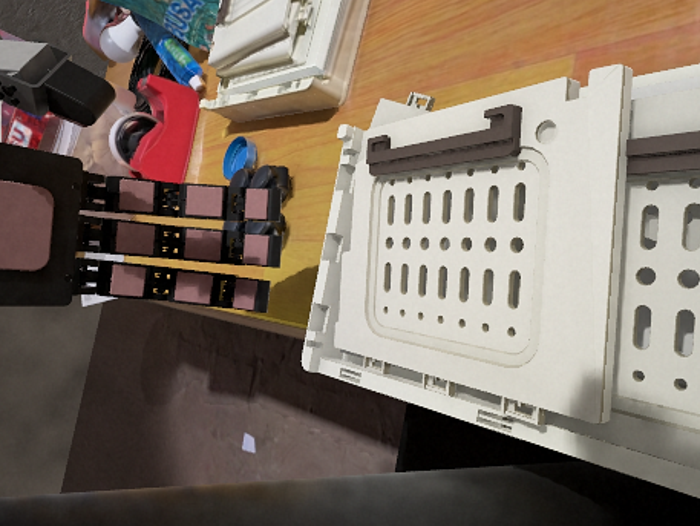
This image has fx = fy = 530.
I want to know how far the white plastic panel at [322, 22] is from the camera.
52.3 cm
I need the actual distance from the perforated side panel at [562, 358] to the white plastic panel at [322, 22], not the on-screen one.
39.7 cm
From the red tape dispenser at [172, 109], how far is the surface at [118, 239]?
44.4 cm
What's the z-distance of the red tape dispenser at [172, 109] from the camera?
77.4 cm
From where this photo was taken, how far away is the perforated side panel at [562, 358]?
28.8 cm
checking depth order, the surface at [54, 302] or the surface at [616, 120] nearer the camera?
the surface at [616, 120]
